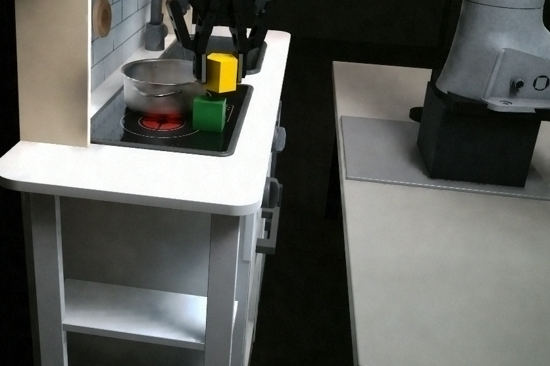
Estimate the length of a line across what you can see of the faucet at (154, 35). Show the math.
True size ≈ 4.8 cm
Endpoints: (154, 51), (155, 25)
Apparent size = √((155 − 154)² + (51 − 25)²) = 26 px
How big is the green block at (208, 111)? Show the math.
True size ≈ 4.5 cm
Endpoints: (207, 130), (210, 96)
Apparent size = √((210 − 207)² + (130 − 96)²) = 34 px
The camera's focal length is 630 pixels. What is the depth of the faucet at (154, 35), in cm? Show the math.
Distance from the camera = focal length × true size ÷ apparent size = 630 × 4.8 ÷ 26 = 116.3 cm
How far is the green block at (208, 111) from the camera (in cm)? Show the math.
Distance from the camera = focal length × true size ÷ apparent size = 630 × 4.5 ÷ 34 = 83.4 cm
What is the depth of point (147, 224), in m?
0.768
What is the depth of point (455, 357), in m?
0.621
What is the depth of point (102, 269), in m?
0.802
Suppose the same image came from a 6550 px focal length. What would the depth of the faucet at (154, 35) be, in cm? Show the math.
Distance from the camera = focal length × true size ÷ apparent size = 6550 × 4.8 ÷ 26 = 1209.2 cm
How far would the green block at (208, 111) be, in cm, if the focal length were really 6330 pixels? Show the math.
Distance from the camera = focal length × true size ÷ apparent size = 6330 × 4.5 ÷ 34 = 837.8 cm
